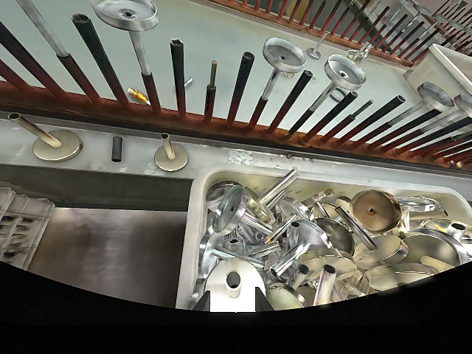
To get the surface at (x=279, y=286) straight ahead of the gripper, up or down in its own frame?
down
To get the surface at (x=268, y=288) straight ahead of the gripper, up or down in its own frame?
down
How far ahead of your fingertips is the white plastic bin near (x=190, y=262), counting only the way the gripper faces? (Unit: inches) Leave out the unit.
1.6
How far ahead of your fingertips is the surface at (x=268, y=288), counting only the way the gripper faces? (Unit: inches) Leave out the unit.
2.3
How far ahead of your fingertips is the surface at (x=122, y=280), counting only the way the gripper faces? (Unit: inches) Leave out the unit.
8.6
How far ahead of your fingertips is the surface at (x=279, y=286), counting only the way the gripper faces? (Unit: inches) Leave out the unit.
1.9
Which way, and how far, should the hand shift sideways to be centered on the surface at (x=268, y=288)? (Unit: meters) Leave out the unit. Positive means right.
+0.041
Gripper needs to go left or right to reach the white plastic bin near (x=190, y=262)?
left
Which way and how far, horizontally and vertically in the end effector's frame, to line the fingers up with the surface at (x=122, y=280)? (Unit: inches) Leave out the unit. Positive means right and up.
(-10.4, -7.2)
